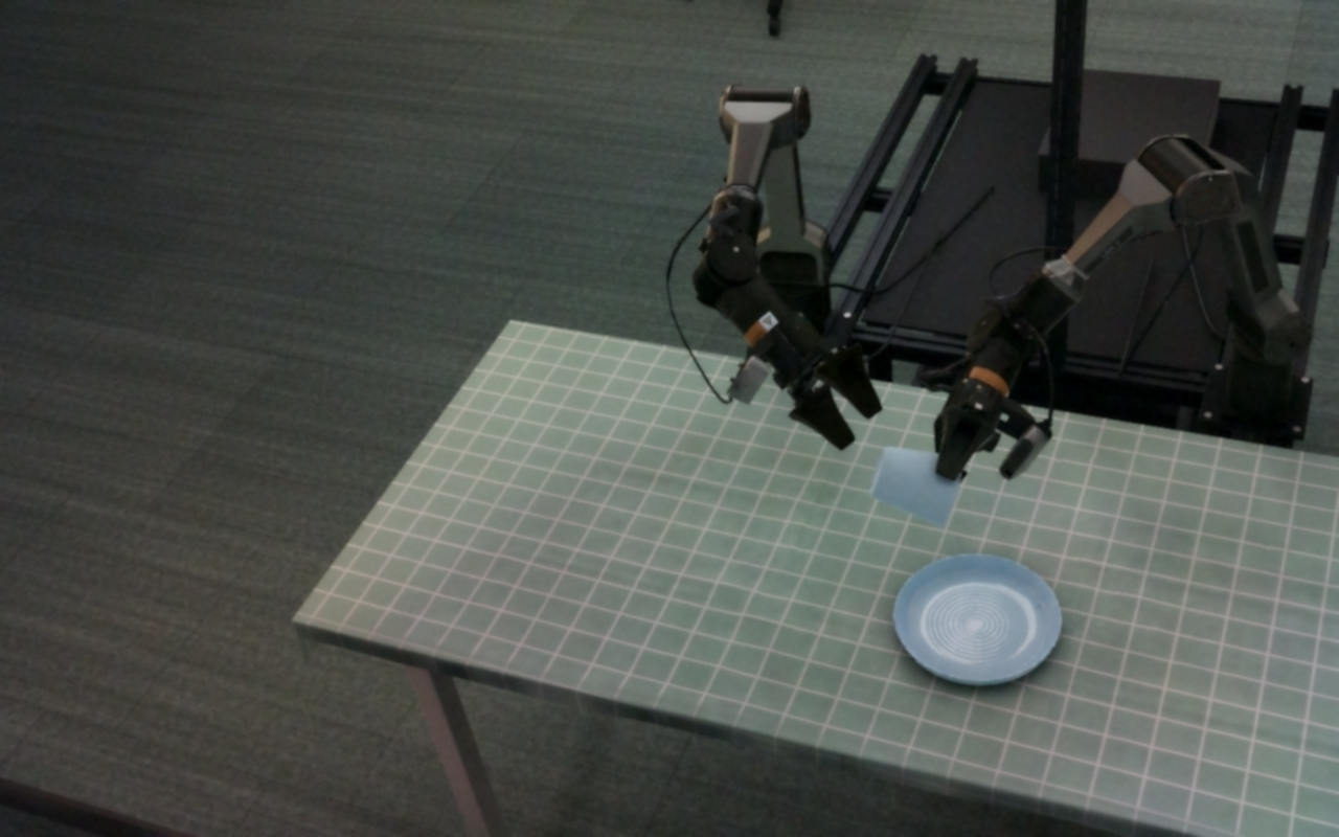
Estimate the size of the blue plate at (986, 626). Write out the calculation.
Actual size ≈ 18.4 cm
Opposite edges: (893, 619), (1061, 619)
Apparent size = 1061 - 893 = 168 px
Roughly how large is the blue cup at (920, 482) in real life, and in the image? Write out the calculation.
Actual size ≈ 9.6 cm
Opposite edges: (875, 464), (956, 497)
Apparent size = sqrt((956 - 875)^2 + (497 - 464)^2) = 87 px
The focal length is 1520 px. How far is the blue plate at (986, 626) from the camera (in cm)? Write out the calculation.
Depth = focal length * actual size / apparent size = 1520 * 18.4 / 168 = 166.5 cm
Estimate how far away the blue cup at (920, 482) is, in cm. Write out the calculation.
Depth = focal length * actual size / apparent size = 1520 * 9.6 / 87 = 167.7 cm
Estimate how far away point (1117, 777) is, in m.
1.541
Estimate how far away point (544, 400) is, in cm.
209.2
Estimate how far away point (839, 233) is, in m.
2.291
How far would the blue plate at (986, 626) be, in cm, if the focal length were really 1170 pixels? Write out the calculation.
Depth = focal length * actual size / apparent size = 1170 * 18.4 / 168 = 128.1 cm
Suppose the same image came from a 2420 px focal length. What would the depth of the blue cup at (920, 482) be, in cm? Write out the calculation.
Depth = focal length * actual size / apparent size = 2420 * 9.6 / 87 = 267.0 cm
